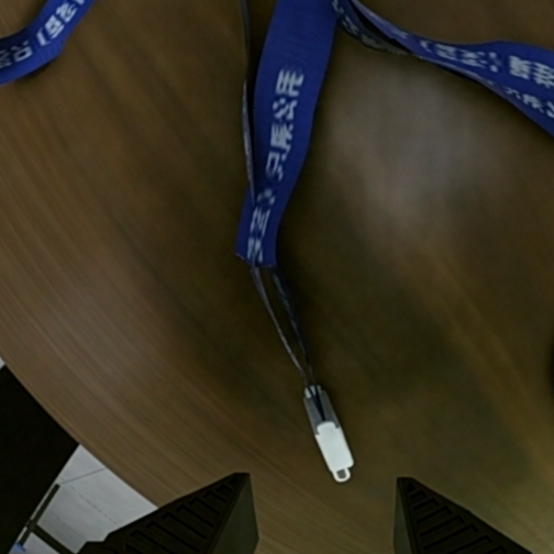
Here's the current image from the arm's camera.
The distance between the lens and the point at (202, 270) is 147 mm.
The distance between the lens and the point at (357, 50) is 106 mm.
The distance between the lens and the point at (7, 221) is 160 mm.
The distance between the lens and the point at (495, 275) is 126 mm.
